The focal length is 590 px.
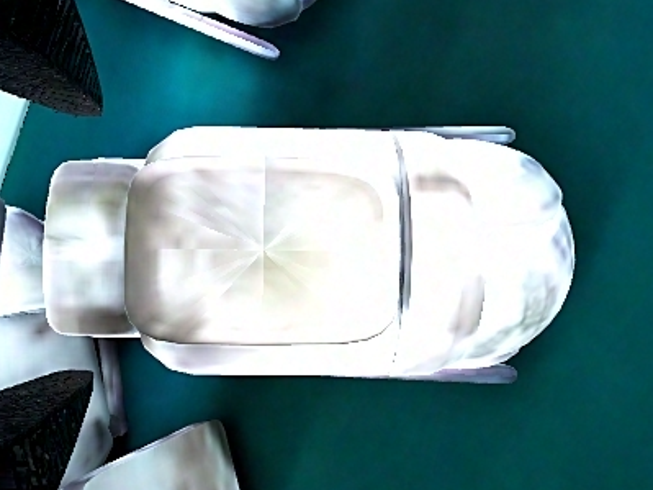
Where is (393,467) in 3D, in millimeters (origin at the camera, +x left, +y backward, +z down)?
(-28, -260, 96)

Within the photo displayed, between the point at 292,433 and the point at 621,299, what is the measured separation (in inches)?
6.01

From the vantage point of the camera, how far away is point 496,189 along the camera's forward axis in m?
0.172

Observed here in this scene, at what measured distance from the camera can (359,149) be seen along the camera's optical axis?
182 millimetres

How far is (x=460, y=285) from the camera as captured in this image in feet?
0.546

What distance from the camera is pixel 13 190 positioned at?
1.097ft

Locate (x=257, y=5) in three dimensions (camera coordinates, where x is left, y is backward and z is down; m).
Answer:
(0.028, -0.231, -0.097)

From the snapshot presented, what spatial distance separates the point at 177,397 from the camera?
296mm

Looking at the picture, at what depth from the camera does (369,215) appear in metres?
0.158

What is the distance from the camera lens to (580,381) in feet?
0.773

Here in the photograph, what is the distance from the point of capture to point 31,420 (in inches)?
5.48

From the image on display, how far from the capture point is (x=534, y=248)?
6.81 inches

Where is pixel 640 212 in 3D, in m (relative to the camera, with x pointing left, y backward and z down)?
(-0.121, -0.229, -0.013)
